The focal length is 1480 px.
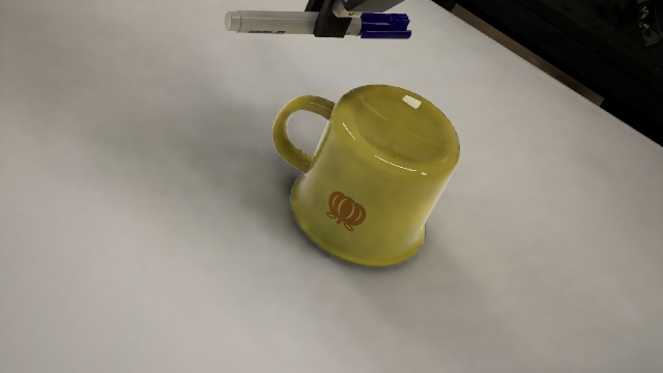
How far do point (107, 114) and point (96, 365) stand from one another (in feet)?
0.706

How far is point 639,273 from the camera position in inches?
42.19

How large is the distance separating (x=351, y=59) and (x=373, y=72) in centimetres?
1.9

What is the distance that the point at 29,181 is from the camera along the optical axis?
94.3 cm

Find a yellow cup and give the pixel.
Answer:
[394,140]

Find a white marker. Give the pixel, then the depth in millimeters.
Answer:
[267,18], 949 millimeters

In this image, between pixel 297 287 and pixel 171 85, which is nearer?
pixel 297 287

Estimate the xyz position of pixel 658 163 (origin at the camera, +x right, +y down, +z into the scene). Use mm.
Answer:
(260, -19, 1172)

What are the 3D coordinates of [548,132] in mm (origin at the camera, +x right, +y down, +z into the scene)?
(170, -43, 1155)

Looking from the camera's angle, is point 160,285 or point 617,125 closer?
point 160,285

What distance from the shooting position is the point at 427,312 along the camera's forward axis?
975 mm

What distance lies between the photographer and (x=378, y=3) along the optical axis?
0.908 metres

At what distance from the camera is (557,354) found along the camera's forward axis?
986mm

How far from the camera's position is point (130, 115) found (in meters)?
1.016

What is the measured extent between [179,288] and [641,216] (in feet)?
1.269

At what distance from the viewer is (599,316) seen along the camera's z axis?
1.026 metres

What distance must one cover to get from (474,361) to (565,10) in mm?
379

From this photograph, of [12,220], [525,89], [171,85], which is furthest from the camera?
[525,89]

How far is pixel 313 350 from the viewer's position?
920 millimetres
